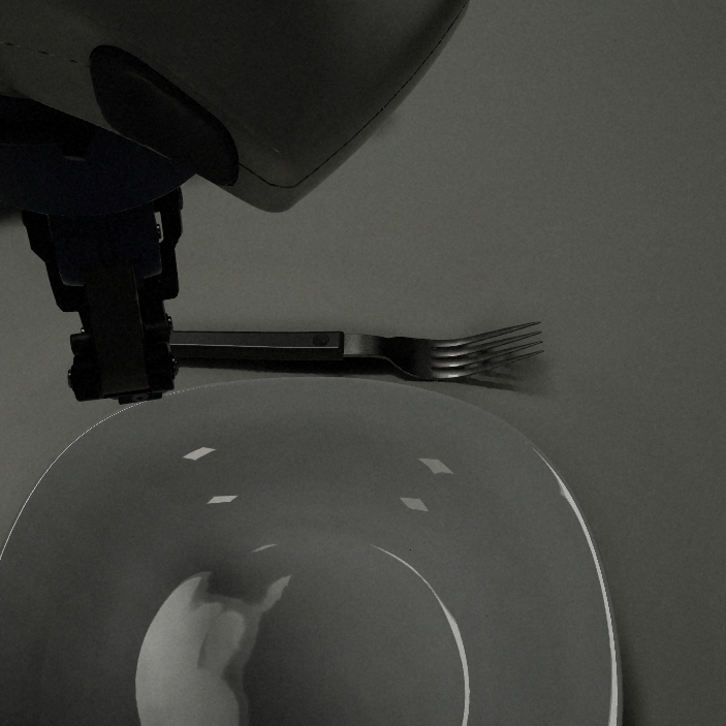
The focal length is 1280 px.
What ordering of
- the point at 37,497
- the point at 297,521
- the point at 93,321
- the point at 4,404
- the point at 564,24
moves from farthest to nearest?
1. the point at 564,24
2. the point at 4,404
3. the point at 297,521
4. the point at 37,497
5. the point at 93,321

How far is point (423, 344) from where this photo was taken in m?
0.548

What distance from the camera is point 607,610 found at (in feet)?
1.417

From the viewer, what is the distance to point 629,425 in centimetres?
52.8

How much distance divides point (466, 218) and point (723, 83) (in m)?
0.172

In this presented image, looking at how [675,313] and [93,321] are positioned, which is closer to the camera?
[93,321]

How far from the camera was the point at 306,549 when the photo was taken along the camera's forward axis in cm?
48.3

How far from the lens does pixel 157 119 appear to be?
0.233 metres

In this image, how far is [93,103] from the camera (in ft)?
0.783

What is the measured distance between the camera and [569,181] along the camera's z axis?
0.616 metres

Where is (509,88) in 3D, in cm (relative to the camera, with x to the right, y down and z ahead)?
(7.5, -14.1, 65.7)

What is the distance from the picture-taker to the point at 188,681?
17.65 inches

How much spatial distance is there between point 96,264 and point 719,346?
32.8 cm

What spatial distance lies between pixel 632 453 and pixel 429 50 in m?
0.309

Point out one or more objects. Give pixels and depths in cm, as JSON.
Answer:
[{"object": "cutlery", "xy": [187, 343], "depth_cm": 53.5}]

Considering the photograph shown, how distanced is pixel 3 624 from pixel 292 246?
23.0 centimetres

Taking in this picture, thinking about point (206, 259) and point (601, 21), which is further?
point (601, 21)

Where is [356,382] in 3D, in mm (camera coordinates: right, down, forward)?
(-2, 7, 487)
